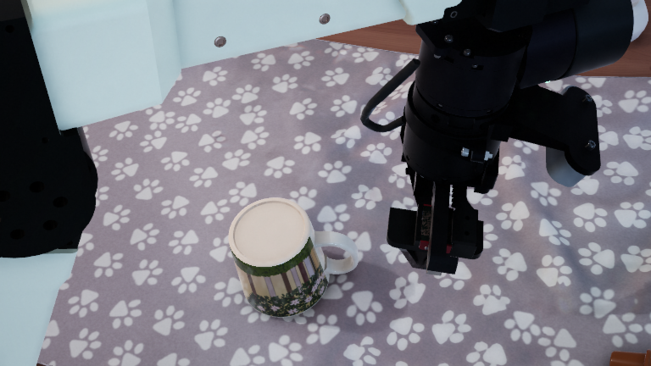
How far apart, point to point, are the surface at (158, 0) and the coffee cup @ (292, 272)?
36.5 cm

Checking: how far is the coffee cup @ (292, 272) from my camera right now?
61.7 cm

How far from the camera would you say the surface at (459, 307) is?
65.1 cm

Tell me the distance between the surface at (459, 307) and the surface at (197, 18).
42.1 cm

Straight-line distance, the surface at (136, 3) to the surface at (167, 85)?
4.4 cm

